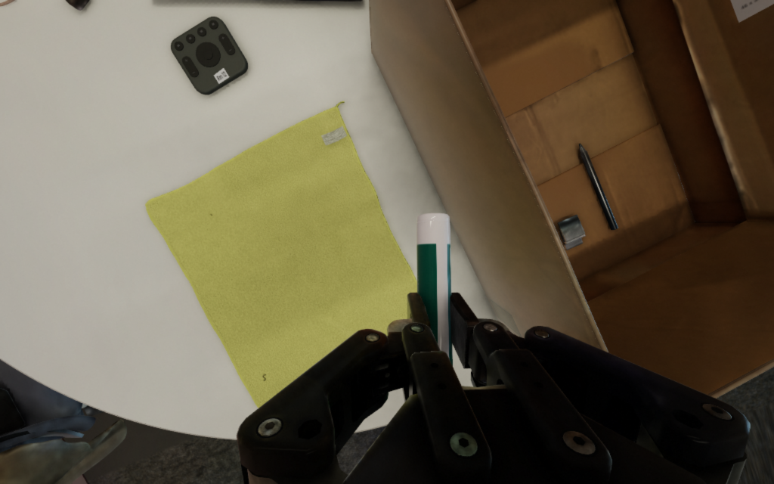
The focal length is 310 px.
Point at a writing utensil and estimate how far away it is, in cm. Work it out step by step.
Location: (607, 214)
Edges: (579, 143), (615, 229)
Size in pixels = √((615 - 579)² + (229 - 143)²) = 93 px
Real size ≈ 14.3 cm
Distance = focal length · real size / size in pixels = 310 · 14.3 / 93 = 47.7 cm
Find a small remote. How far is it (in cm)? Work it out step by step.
Location: (199, 44)
Edges: (184, 71), (235, 40)
Size in pixels = √((235 - 184)² + (71 - 40)²) = 60 px
Real size ≈ 8.4 cm
Distance = focal length · real size / size in pixels = 310 · 8.4 / 60 = 43.4 cm
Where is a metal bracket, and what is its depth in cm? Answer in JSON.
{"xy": [568, 227], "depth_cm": 46.8}
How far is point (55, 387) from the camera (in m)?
0.480
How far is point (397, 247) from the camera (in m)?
0.479
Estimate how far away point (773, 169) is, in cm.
36.5
